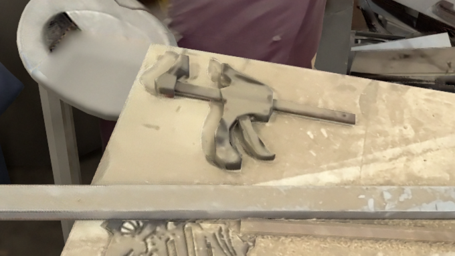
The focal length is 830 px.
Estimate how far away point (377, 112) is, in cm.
133.9
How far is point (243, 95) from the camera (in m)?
1.311
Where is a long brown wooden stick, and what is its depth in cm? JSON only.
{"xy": [387, 232], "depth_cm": 117.1}
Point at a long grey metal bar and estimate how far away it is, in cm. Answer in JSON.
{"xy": [95, 198], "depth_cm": 115.3}
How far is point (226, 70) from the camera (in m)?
1.347
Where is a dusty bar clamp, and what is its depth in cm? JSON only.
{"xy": [237, 106], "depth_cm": 129.3}
